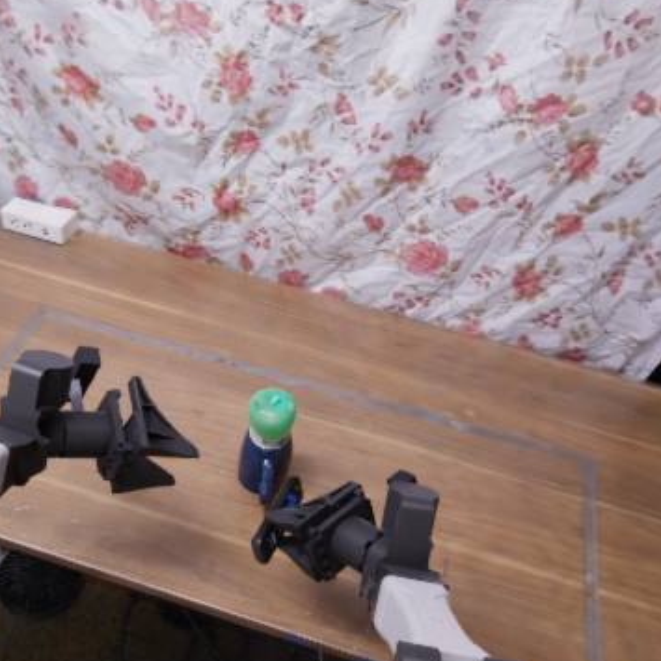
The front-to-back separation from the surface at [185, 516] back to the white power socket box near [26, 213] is 43 cm.
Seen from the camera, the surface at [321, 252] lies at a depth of 142 cm.
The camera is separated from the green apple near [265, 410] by 98 cm.
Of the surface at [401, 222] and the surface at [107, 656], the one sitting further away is the surface at [107, 656].
